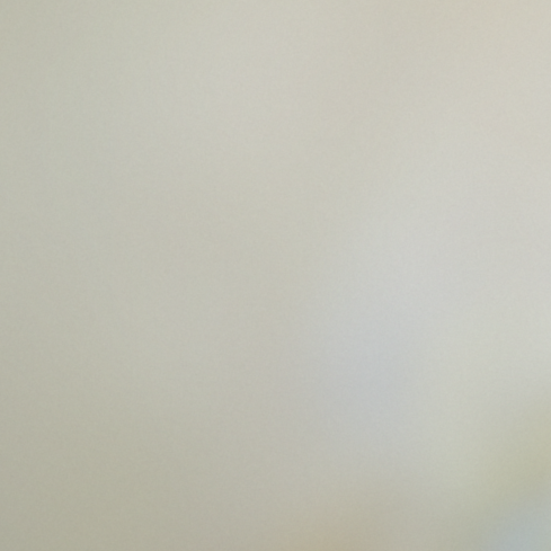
Q1. What's the depth of the spot at pixel 257,313 in this frame? (in cm) Leave out the unit.
A1. 106.9

Q2. Could you estimate how far the spot at pixel 432,460 is from the camera? (in cm) Leave out the unit.
A2. 122.1

Q3. Compute the norm of the vector from the spot at pixel 236,240 to the spot at pixel 330,131. (in cm) Leave out the unit.
A3. 29.1

Q4. Distance between the spot at pixel 460,171 and the spot at pixel 257,313 please
(in cm) Leave out the unit.
A4. 54.3

Q5. What's the camera's distance to the spot at pixel 460,171? (in cm) Leave out the unit.
A5. 122.5

Q6. How far away does the spot at pixel 212,224 sit from the point where this was shot? (in cm) Leave out the unit.
A6. 102.9

Q7. In this picture, how far from the camera is the spot at pixel 236,240? (in cm) Leave out the unit.
A7. 104.7

Q8. How far apart are the spot at pixel 432,460 and the spot at pixel 212,224 in real space, point to point? (in cm) Leave out the unit.
A8. 65.2

